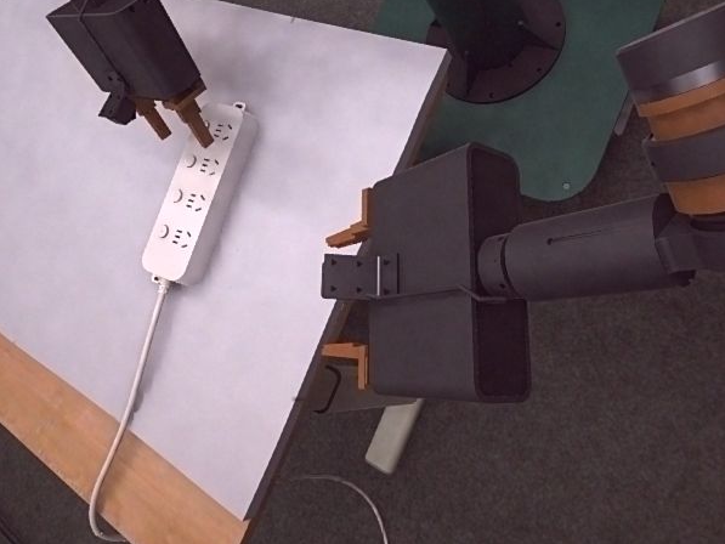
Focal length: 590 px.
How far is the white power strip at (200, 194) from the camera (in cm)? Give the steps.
Physical size ≈ 22.6 cm
Opposite edges: (163, 293), (235, 102)
Size in pixels = √((235 − 163)² + (293 − 102)²) = 204 px
Depth = focal length × physical size / size in pixels = 590 × 22.6 / 204 = 65.4 cm
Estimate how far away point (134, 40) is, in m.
0.51
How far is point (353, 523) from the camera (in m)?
1.18
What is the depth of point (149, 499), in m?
0.63
